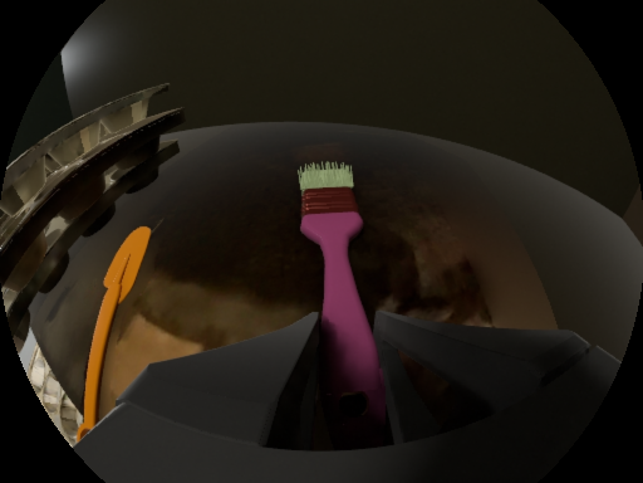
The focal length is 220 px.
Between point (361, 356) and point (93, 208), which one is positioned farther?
point (93, 208)

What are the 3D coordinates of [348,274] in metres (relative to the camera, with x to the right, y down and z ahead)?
(0.013, 0.016, 0.106)

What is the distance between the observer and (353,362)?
75mm

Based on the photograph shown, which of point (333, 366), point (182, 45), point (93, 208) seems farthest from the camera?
point (182, 45)

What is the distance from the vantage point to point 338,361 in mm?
76

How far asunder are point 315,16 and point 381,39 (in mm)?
108

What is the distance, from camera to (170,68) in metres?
0.291

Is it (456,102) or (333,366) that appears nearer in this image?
(333,366)

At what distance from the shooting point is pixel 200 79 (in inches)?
12.33

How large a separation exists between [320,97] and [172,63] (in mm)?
336

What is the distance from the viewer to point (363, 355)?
77 mm

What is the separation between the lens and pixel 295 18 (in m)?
0.225

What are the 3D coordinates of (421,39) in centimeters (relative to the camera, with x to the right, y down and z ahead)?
(15.2, -30.7, 21.6)

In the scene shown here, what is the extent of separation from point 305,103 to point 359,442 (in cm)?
41.5

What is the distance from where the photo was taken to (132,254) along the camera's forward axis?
125mm

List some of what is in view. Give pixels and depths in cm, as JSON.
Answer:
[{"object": "purple handled brush", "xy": [320, 194], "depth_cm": 15.7}, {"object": "muffin tin", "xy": [104, 120], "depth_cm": 14.2}, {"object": "orange utensil", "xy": [129, 266], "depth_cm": 11.7}]

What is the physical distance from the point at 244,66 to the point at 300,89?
0.386 feet

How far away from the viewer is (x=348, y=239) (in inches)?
4.99
